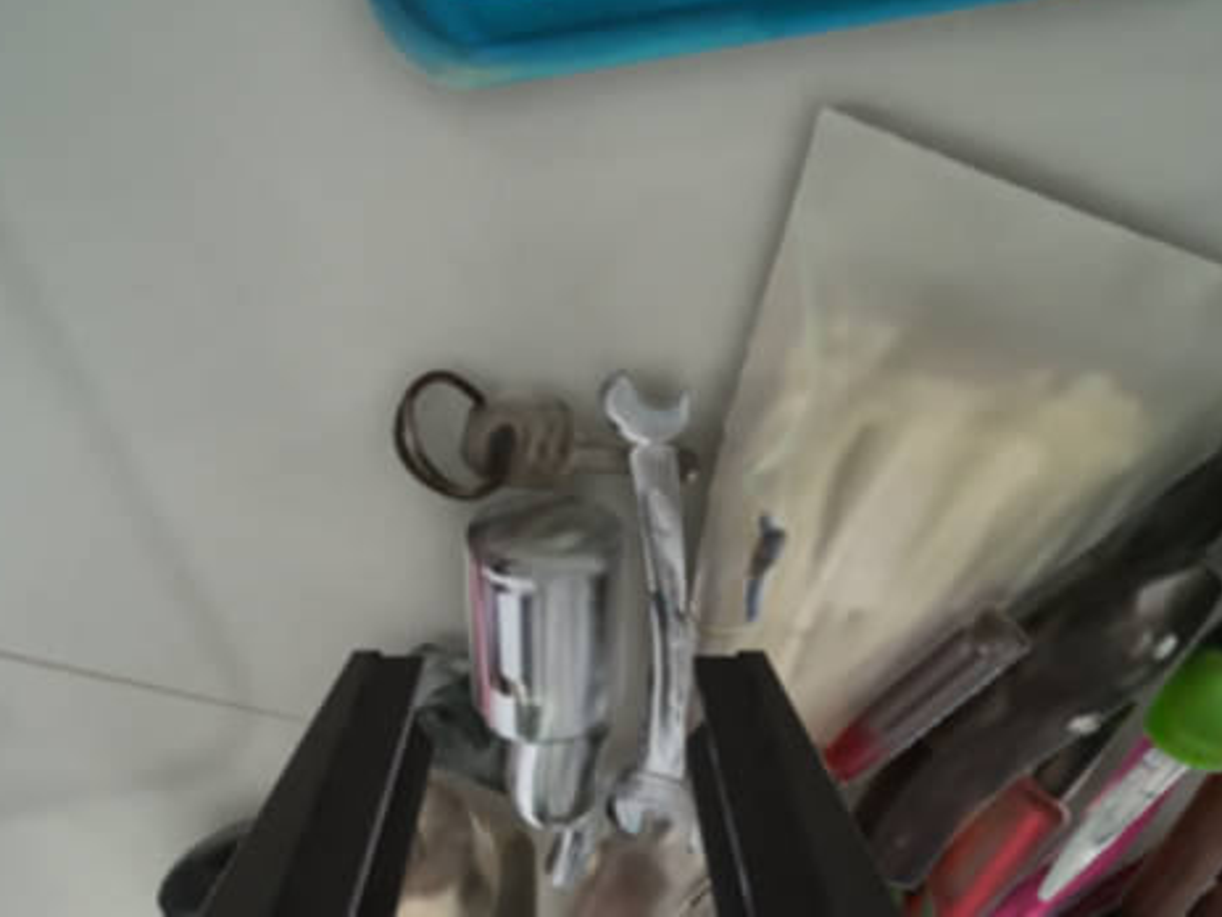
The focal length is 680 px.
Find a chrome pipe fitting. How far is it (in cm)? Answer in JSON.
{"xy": [557, 602], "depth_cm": 12.0}
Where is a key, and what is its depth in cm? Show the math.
Pixel: (501, 444)
Edges: (395, 422), (626, 476)
Apparent size = sqrt((626 - 395)^2 + (476 - 422)^2) = 237 px
Actual size ≈ 4.8 cm
Depth = focal length * actual size / apparent size = 680 * 4.8 / 237 = 13.8 cm
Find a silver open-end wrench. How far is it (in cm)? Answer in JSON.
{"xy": [617, 404], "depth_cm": 13.6}
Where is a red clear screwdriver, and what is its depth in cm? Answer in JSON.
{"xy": [933, 678], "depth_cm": 14.4}
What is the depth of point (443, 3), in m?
0.11
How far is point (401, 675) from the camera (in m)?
0.11
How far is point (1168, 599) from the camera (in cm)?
14.2
